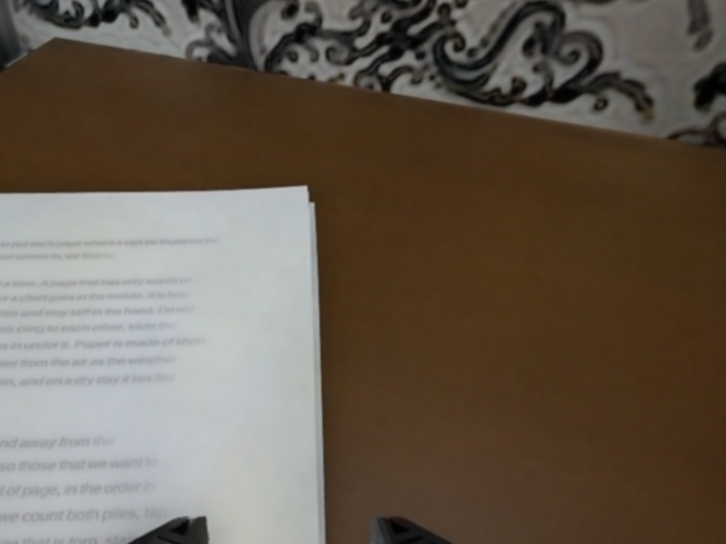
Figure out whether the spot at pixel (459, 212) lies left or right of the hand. right
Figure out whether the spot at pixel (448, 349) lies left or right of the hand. right
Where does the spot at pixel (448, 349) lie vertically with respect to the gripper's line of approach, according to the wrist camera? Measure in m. 0.003 up
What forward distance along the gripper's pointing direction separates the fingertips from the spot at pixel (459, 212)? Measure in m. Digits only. 0.136
